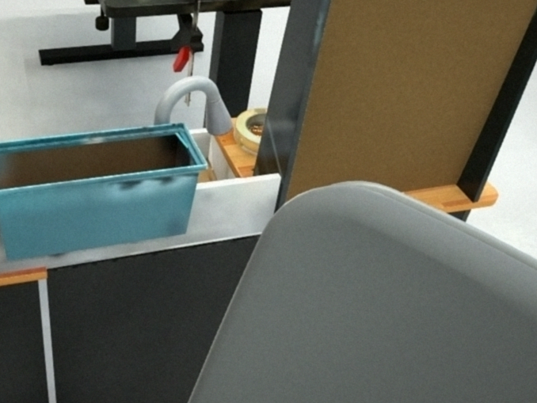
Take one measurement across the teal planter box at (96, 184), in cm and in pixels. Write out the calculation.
Actual size ≈ 14.5 cm
Edges: (91, 132), (104, 246)
Size in pixels = √((104 − 91)² + (246 − 132)²) = 115 px
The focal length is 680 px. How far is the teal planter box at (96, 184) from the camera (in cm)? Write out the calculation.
Depth = focal length × actual size ÷ size in pixels = 680 × 14.5 ÷ 115 = 85.7 cm
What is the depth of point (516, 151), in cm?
219.6
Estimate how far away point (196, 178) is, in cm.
83.1
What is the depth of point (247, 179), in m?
0.92
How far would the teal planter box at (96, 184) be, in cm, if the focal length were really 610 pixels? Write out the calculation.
Depth = focal length × actual size ÷ size in pixels = 610 × 14.5 ÷ 115 = 76.9 cm
